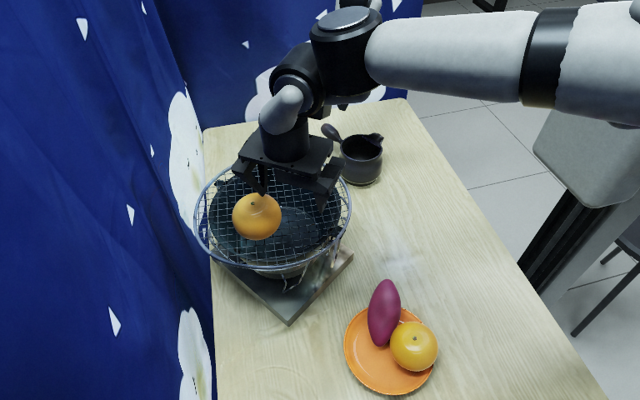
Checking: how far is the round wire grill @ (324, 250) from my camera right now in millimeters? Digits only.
574
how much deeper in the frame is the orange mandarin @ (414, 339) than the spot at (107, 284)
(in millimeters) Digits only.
301
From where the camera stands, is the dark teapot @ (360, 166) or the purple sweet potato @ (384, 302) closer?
purple sweet potato
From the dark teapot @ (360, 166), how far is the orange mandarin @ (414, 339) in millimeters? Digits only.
395
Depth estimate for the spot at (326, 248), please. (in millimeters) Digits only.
576
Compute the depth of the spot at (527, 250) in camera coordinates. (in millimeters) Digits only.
977
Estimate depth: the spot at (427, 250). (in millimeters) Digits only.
789
